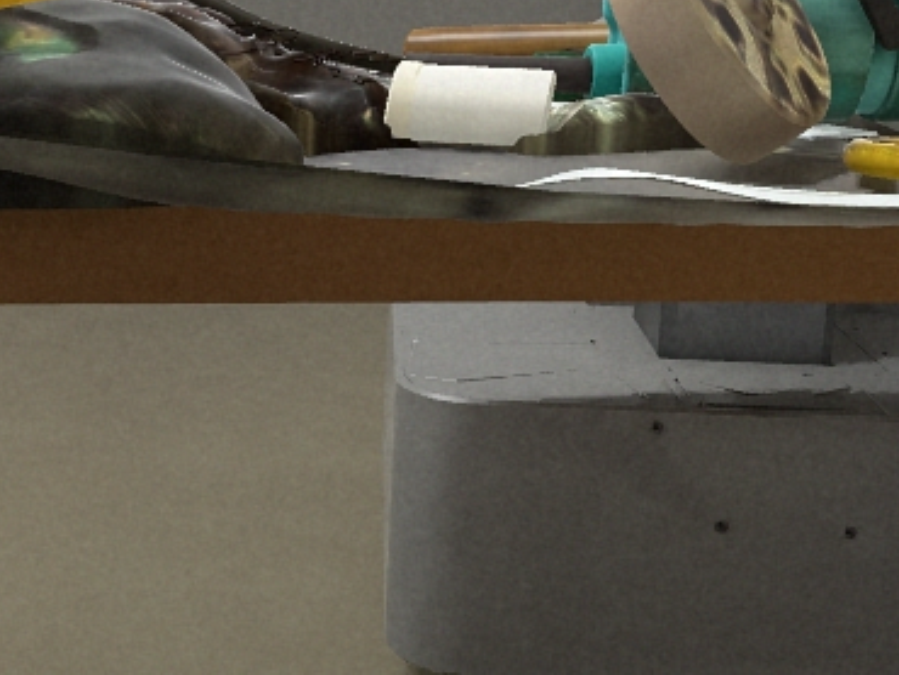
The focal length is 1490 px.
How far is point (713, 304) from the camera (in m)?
1.053
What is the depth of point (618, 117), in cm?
54.1
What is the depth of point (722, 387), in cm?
98.8
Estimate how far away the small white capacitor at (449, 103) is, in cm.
52.5
